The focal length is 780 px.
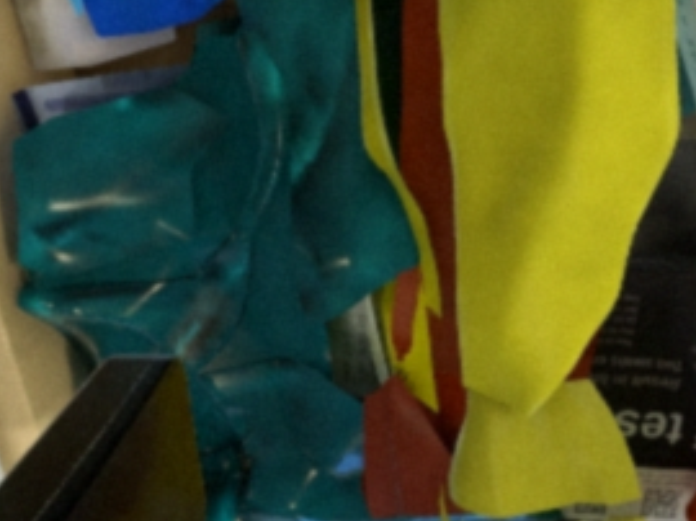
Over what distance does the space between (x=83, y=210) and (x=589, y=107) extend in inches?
6.31

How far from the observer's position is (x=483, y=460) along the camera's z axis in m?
0.184

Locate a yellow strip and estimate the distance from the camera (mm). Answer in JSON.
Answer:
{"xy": [578, 107], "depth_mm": 142}

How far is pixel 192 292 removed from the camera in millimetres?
256

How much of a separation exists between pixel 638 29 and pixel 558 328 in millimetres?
62

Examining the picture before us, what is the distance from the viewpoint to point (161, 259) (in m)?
0.252

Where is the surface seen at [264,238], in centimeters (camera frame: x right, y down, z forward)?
(-2.3, -0.6, 23.9)

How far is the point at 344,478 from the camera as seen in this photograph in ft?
0.899

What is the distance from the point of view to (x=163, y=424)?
0.250ft

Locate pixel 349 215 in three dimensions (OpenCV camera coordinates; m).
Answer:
(0.002, -0.013, 0.225)

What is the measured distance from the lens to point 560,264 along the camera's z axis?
0.156 meters

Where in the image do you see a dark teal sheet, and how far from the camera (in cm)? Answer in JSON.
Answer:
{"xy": [269, 207], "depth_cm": 23.7}

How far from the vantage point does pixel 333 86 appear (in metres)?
0.232

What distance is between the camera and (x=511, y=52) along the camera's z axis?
0.154 metres

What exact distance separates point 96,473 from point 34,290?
0.693 ft

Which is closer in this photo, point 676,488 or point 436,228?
point 436,228
